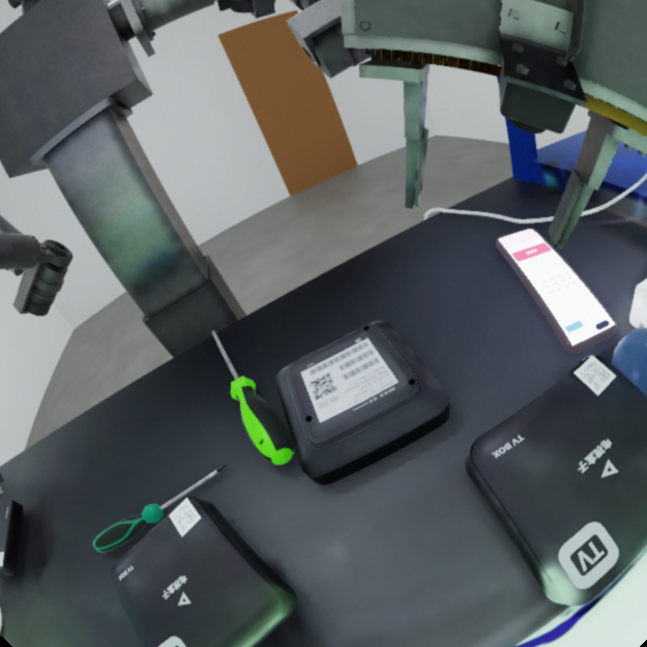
Question: Report the depth value at the screwdriver seen at <259, 425>. (Unit: meters)
Answer: Approx. 0.223 meters

Question: Which one is closer to the lens, pixel <409, 80> or the black box seen at <346, 410>, in this image?
Answer: Pixel <409, 80>

Question: What is the depth value of the smartphone seen at <576, 310>? (Unit: meters)
Answer: Approx. 0.207 meters

Question: In terms of distance to the camera, which is greater: pixel <335, 478> or pixel <607, 405>?
Answer: Pixel <335, 478>

Question: Depth check: which is nearer the camera, pixel <571, 325> or pixel <129, 82>?
Answer: Pixel <571, 325>

Question: If I'm looking through this camera, how far away is pixel <51, 164>? (Unit: meters)
Answer: Approx. 0.329 meters

Question: Let me check the distance from the black box seen at <346, 410> to pixel <607, 405>. (Unit: meters)
Answer: Approx. 0.165 meters

Question: distance the smartphone seen at <576, 310> and pixel <571, 325>
(Unit: meters)
Answer: Approx. 0.020 meters

